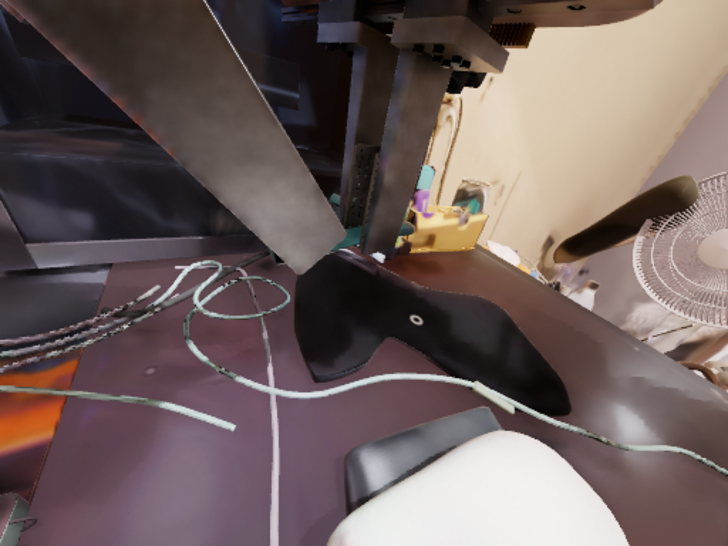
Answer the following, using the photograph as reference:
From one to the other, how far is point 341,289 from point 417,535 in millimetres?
191

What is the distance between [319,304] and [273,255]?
0.127 m

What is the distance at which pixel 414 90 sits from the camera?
0.098 meters

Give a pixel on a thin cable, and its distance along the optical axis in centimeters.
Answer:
(108, 398), 15.0 centimeters

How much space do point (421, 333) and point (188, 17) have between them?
22.2 centimetres

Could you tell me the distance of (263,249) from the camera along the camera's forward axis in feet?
0.976

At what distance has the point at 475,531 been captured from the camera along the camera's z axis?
0.276 ft

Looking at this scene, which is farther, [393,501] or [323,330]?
[323,330]

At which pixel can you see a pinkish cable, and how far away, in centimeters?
(275,458), 13.8 centimeters

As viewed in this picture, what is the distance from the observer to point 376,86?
11.4 centimetres

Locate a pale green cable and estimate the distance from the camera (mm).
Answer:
(481,390), 171 mm

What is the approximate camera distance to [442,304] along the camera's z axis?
268 millimetres

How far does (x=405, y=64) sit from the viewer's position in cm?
9.4

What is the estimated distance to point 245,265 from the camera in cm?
28.3

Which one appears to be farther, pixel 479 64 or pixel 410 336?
pixel 410 336

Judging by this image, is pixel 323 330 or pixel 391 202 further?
pixel 323 330

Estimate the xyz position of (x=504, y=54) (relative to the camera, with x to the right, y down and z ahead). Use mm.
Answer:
(51, -79, 94)

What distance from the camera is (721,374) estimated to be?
29.9 centimetres

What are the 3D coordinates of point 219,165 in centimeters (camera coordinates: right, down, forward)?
(-3.7, -2.7, 6.6)

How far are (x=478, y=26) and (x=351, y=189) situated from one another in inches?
2.95
